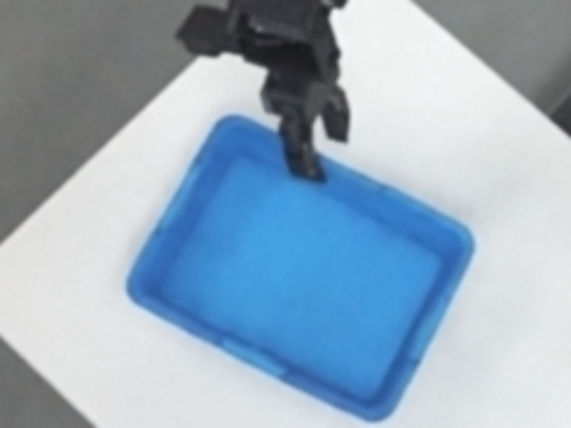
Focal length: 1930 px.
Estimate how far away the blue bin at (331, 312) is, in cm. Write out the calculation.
Physical span ≈ 31.9 cm
Opposite edges: (171, 200), (434, 332)
Span in pixels = √((434 − 171)² + (332 − 200)²) = 294 px
Distance = focal length × physical span / span in pixels = 1930 × 31.9 / 294 = 209.4 cm
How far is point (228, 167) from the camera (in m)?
2.176
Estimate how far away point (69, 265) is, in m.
2.130
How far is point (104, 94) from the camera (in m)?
2.974
